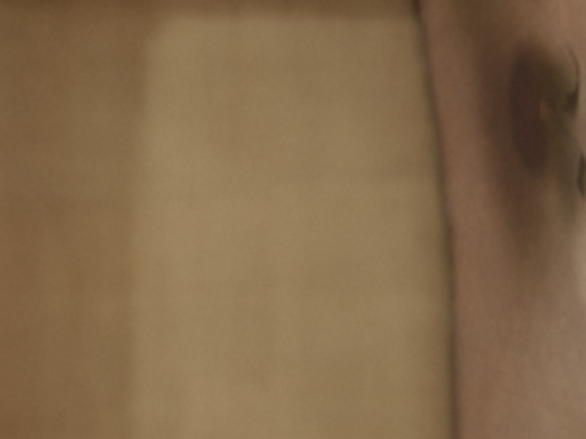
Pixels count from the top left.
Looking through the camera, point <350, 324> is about 0.577m away.
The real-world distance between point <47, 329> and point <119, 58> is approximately 0.173m.
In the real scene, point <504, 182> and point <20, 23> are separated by 0.321m, point to point.
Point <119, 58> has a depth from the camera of 0.587m.
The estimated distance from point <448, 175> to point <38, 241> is 0.255m.
